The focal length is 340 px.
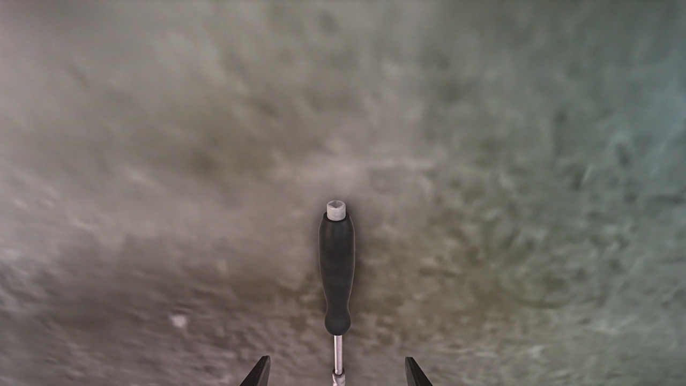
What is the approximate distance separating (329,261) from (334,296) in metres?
0.028

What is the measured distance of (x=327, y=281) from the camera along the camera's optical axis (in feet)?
0.665

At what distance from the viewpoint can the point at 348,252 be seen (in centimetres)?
19.3

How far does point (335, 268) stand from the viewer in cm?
19.5

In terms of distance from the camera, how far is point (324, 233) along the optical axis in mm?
189

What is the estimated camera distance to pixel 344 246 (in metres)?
0.190

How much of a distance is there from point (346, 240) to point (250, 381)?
0.088 meters

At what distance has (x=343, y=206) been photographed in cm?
18.6

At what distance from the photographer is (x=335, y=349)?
0.241m

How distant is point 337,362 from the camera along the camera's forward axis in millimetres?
245

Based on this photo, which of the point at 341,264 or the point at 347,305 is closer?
the point at 341,264

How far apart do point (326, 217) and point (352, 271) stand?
0.040m

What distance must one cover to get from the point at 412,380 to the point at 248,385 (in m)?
0.058

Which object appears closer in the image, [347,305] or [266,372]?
[266,372]

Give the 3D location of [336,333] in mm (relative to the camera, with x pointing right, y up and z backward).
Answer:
(-4, -93, -223)

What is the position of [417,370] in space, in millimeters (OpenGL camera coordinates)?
(28, -66, -125)

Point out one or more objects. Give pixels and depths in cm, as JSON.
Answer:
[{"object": "black handled screwdriver", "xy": [342, 276], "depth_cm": 19.9}]
